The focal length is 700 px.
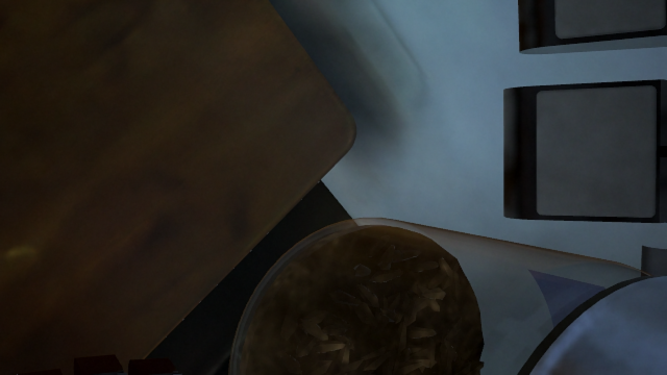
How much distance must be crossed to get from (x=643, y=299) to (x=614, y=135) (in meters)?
0.043

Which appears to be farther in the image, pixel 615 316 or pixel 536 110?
pixel 536 110

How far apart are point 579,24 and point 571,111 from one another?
18 millimetres

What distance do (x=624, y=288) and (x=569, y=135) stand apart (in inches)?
1.59

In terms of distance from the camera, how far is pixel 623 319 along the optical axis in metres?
0.105

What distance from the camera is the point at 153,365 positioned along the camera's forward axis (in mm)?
531

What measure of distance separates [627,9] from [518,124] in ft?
0.103

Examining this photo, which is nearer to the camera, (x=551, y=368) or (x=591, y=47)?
(x=551, y=368)

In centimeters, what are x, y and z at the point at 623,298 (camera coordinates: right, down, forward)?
(4.6, 1.8, 11.1)

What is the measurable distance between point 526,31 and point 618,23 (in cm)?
1.8

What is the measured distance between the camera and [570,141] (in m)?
0.144

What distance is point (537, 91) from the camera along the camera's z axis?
0.148m

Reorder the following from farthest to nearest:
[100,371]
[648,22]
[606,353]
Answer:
[100,371], [648,22], [606,353]

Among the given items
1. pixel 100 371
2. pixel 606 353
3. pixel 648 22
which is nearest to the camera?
pixel 606 353

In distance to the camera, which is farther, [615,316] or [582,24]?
[582,24]

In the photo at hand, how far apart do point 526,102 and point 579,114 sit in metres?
0.012

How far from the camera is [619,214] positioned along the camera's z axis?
0.141 metres

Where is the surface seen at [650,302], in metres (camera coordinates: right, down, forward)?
(0.049, 0.018, 0.107)

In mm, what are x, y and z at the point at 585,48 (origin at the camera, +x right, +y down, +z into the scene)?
(53, -30, 149)

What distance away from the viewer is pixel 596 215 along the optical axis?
14.3 cm

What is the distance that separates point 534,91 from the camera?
14.8 centimetres

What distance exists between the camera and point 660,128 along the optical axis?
0.139 m

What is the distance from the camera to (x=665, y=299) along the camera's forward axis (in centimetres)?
10.7
